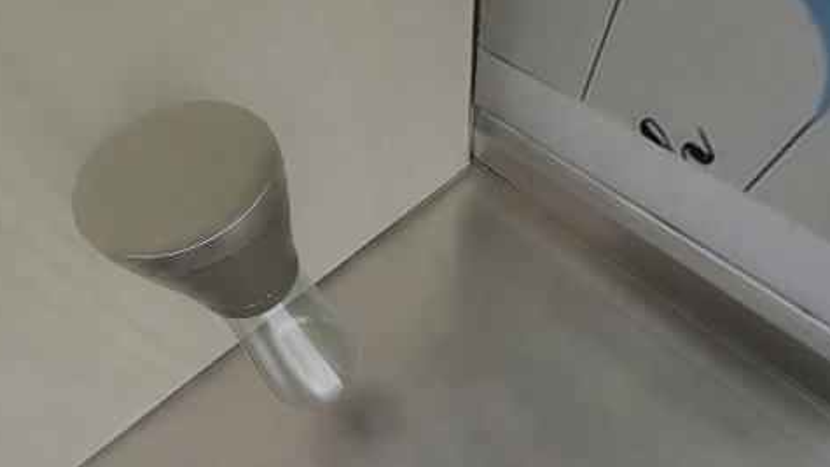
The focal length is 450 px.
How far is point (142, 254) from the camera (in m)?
0.12
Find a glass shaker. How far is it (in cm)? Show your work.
Position in the image: (317, 338)
Edge pixels: (256, 373), (341, 316)
Apparent span = sqrt((341 - 256)^2 + (373 - 316)^2) = 102 px
True span ≈ 5.4 cm
Depth = focal length * true span / apparent span = 450 * 5.4 / 102 = 23.8 cm
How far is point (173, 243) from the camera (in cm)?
12.2
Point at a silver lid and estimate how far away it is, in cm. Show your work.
Position in the image: (205, 195)
Edge pixels: (82, 237), (276, 140)
Apparent span = sqrt((276 - 82)^2 + (237 - 140)^2) = 217 px
True span ≈ 6.1 cm
Depth = focal length * true span / apparent span = 450 * 6.1 / 217 = 12.6 cm
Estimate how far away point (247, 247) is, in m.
0.14
